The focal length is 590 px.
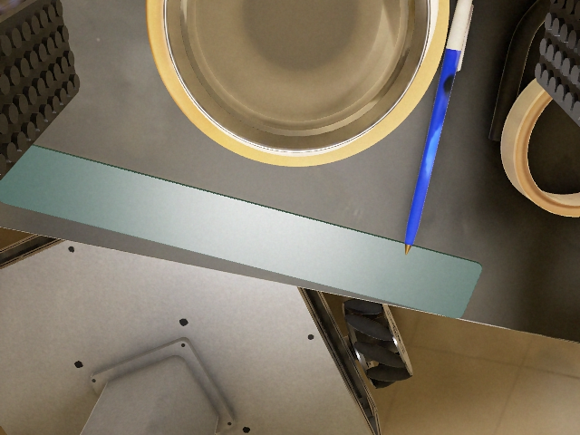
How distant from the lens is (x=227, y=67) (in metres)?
0.21

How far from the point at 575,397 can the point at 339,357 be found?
606 mm

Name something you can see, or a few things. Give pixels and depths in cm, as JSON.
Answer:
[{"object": "blue pen", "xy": [439, 110], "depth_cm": 34.5}, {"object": "green ruler", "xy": [352, 260], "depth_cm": 38.5}]

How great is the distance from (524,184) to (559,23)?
249 millimetres

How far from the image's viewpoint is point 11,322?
2.968 ft

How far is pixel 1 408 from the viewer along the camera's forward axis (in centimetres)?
96.0

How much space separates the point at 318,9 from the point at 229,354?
0.69m

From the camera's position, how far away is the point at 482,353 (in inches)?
50.19

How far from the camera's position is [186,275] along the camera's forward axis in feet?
2.86

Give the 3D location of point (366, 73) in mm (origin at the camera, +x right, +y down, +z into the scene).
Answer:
(27, -51, 209)

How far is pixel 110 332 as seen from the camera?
0.91 metres

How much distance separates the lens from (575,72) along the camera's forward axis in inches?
3.89

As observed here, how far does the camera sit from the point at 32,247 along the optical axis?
101.8cm

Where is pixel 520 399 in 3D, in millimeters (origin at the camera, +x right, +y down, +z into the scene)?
(514, 405, 1312)

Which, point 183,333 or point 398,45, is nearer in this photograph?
point 398,45

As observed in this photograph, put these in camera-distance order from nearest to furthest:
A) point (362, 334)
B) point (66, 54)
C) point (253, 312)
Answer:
1. point (66, 54)
2. point (253, 312)
3. point (362, 334)

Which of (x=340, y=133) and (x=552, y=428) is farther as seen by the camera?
(x=552, y=428)

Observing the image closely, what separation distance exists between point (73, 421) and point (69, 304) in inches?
8.59
